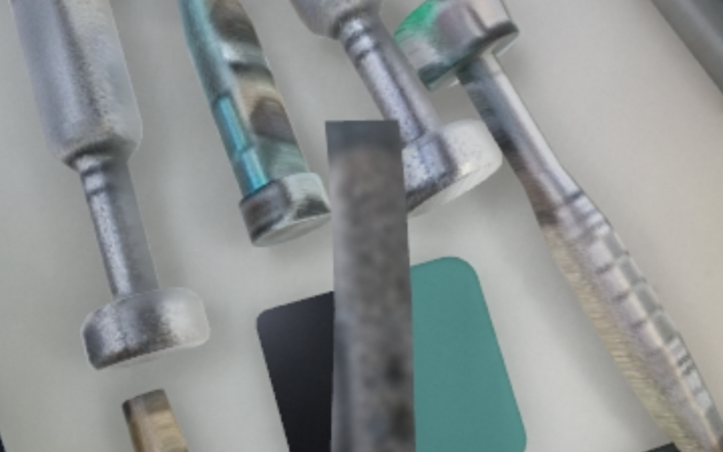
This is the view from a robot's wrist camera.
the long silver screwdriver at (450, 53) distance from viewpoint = 14.5 cm.
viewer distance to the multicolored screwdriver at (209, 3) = 15.1 cm.
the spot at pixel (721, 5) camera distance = 15.8 cm.
